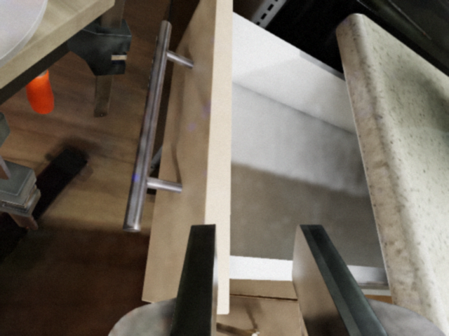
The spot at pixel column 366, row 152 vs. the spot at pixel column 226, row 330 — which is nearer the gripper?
The spot at pixel column 366, row 152

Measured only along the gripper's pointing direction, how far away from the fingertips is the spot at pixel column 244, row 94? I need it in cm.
29.7 centimeters

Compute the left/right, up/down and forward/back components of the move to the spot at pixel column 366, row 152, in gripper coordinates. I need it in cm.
12.4 centimeters right, then 1.9 centimeters down, then 16.7 centimeters forward

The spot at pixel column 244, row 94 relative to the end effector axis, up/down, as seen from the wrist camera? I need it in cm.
2.2 centimeters up

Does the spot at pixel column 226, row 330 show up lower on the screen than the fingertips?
Yes

